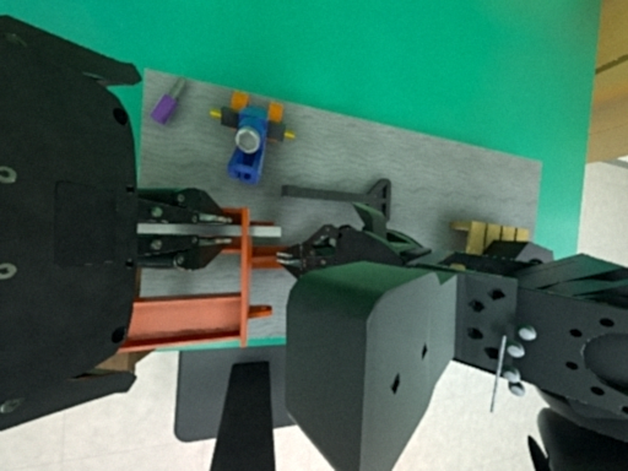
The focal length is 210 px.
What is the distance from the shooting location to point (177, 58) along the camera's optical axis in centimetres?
30.3

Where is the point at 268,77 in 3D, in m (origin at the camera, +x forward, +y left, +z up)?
(0.336, 0.075, 0.258)

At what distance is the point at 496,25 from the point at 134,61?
0.705 m

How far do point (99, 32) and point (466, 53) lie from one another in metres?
0.641

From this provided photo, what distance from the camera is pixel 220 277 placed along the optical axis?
25.5 cm

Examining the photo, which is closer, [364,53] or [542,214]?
[364,53]

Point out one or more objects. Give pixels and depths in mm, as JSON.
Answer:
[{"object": "pin", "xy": [161, 117], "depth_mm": 220}, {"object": "handle", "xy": [334, 196], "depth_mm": 265}, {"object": "pallet", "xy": [480, 228], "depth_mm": 307}, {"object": "blue wheeled assembly", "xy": [249, 117], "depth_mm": 198}]

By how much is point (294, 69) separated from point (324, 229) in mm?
316

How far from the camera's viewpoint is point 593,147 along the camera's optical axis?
1071 millimetres

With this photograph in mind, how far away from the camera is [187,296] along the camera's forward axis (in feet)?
0.544

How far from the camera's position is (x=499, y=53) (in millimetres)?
455

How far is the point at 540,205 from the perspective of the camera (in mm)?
505

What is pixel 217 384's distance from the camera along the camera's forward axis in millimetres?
860

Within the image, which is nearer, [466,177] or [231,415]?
[466,177]

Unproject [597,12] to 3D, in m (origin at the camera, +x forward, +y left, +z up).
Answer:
(0.532, -0.735, 0.576)

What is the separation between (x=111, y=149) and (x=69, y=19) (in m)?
0.431

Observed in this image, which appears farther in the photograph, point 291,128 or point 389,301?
point 291,128

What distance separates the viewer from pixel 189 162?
241 millimetres
